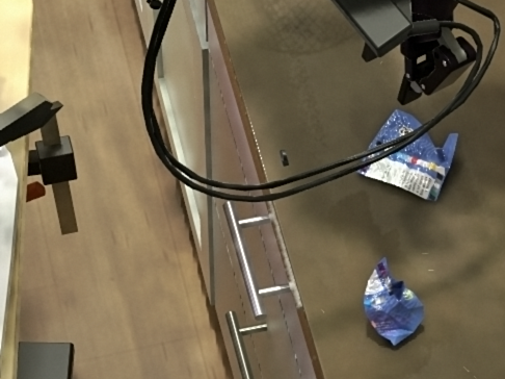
Looking at this photo, what's the depth of the blue wrapper located at (389, 307)? In m, please.

around 1.41 m

i wonder if the blue wrapper located at (389, 307) is wider than 0.083 m

no

